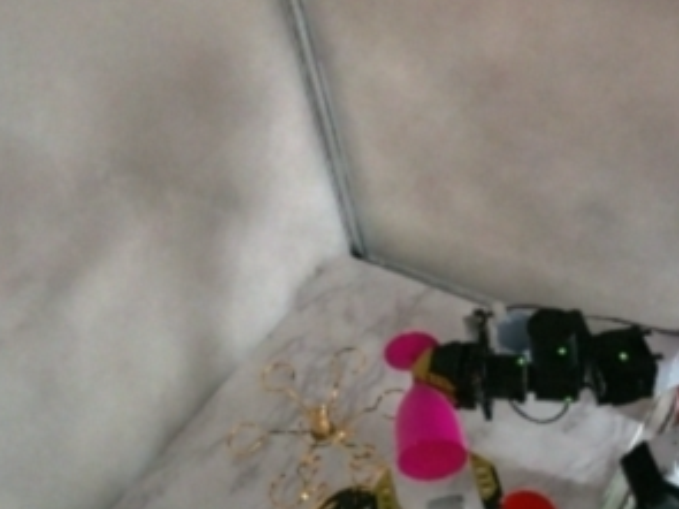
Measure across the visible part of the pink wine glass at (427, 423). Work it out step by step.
Actual span: about 11.5 cm
Edges: (424, 382), (433, 481)
Apparent span = sqrt((433 - 424)^2 + (481 - 382)^2) = 99 px
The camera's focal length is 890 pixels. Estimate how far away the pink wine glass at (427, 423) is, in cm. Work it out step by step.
Distance from the camera = focal length * actual span / apparent span = 890 * 11.5 / 99 = 103.4 cm
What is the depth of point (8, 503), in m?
1.344
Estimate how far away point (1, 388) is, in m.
1.277
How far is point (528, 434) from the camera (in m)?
1.479
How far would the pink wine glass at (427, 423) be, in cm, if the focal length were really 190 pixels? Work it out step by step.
Distance from the camera = focal length * actual span / apparent span = 190 * 11.5 / 99 = 22.1 cm
